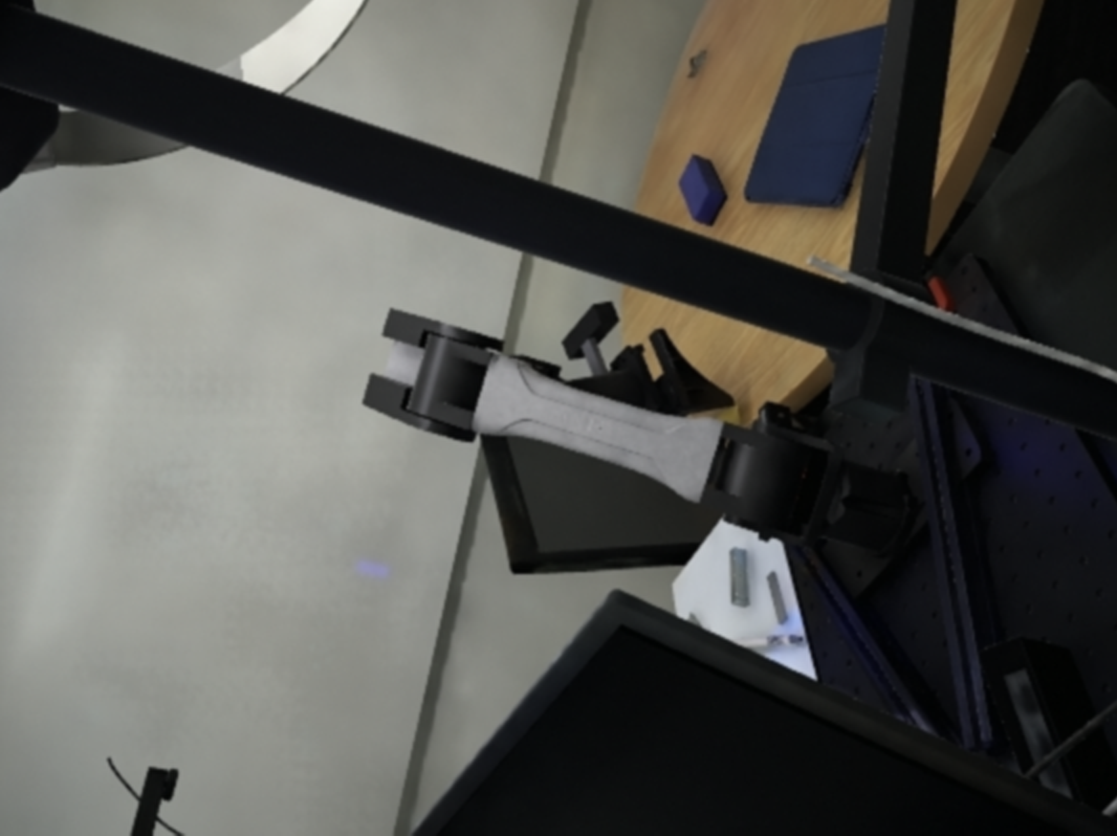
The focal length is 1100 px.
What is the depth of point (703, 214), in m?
1.50
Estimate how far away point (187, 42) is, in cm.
183.5
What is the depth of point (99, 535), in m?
1.69
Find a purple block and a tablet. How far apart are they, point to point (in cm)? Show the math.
Purple block: at (701, 181), depth ~ 151.7 cm
Tablet: at (816, 164), depth ~ 123.0 cm
Offset in the image plane ~ 8.7 cm
Depth offset = 151.7 - 123.0 = 28.7 cm
Total distance = sqrt(offset in the image plane**2 + depth offset**2) = sqrt(8.7**2 + 28.7**2) = 30.0 cm
